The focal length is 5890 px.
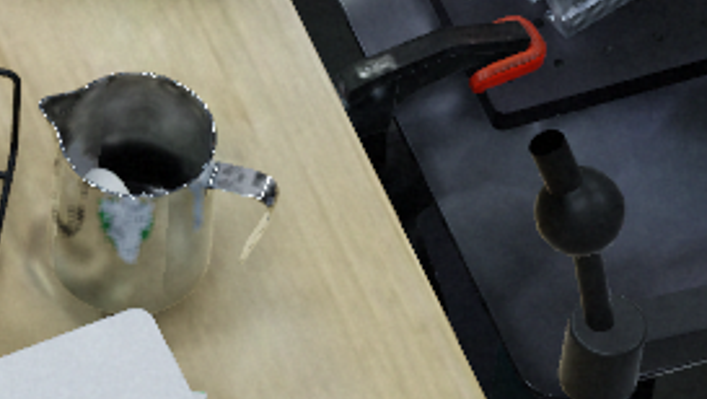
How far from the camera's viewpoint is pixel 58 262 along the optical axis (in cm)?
259.9

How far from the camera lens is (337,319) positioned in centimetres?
261.1

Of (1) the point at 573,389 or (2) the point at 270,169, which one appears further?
(2) the point at 270,169

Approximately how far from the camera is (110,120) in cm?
260.1

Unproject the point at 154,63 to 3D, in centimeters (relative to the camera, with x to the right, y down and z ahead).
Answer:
(-9.1, -6.2, 268.9)

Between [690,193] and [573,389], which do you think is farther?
[690,193]

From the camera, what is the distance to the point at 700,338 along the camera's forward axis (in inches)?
87.09

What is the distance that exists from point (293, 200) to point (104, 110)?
0.352ft

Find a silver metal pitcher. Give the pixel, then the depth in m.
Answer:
(130, 138), 2.616 m

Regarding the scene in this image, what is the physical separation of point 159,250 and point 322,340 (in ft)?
0.294

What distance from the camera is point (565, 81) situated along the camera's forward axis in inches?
107.99

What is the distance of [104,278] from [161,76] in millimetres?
92

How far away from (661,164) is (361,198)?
16.3 centimetres

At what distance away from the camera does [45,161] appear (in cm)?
265.1

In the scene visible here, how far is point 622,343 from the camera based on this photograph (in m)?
2.197

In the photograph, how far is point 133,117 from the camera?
8.540ft

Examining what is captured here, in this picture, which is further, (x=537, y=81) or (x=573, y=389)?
(x=537, y=81)

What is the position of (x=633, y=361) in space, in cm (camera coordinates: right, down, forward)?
(10.5, 6.0, 220.3)
